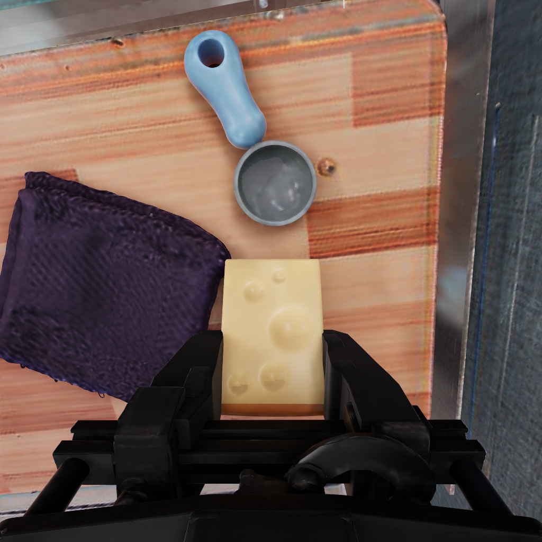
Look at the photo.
From the lens, the scoop spoon @ (x=280, y=169) is about 142 millimetres away.
Seen from the camera, the cheese block @ (x=278, y=321) lies at a depth of 113 millimetres.
In the depth comparison of pixel (x=244, y=509) and pixel (x=228, y=216), the closer one is pixel (x=244, y=509).
A string stretched from the scoop spoon @ (x=280, y=169) to the cheese block @ (x=278, y=321) would measure 73 millimetres.
Of pixel (x=84, y=345) and pixel (x=376, y=26), the one sitting further away is pixel (x=84, y=345).
Pixel (x=59, y=61) is more remote from the camera than pixel (x=165, y=407) by 64 millimetres.
Pixel (x=294, y=322) is at a depth of 114 millimetres.
Straight-line distance, pixel (x=165, y=407) to pixel (x=244, y=509): 28 millimetres.
